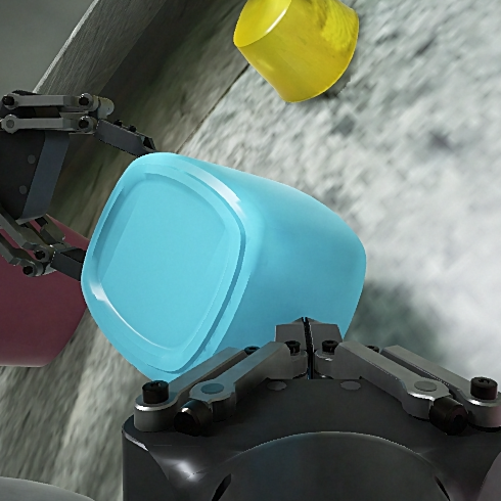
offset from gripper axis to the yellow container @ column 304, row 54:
right 0.008 m; up 0.165 m
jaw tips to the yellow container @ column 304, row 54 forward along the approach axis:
0.205 m
